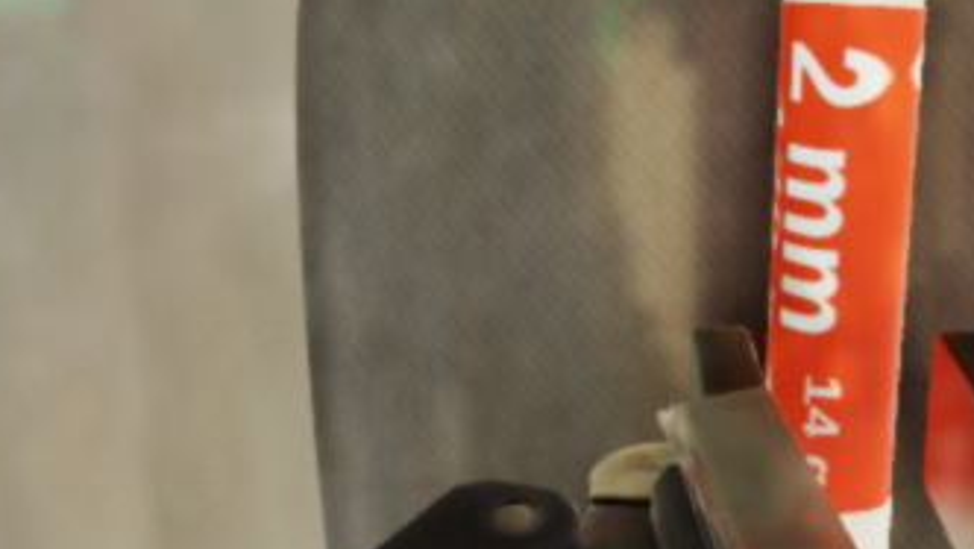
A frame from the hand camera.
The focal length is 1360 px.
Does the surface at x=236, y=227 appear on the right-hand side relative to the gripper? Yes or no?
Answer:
no
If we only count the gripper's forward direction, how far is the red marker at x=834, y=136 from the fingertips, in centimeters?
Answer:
0.6
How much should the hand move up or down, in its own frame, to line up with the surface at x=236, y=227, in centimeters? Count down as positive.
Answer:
10.2
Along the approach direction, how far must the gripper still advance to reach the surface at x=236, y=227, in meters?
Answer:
0.372
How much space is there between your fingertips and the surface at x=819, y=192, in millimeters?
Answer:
26
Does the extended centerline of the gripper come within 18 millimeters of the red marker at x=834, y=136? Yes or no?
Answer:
no
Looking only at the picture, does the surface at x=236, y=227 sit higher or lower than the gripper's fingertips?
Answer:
higher
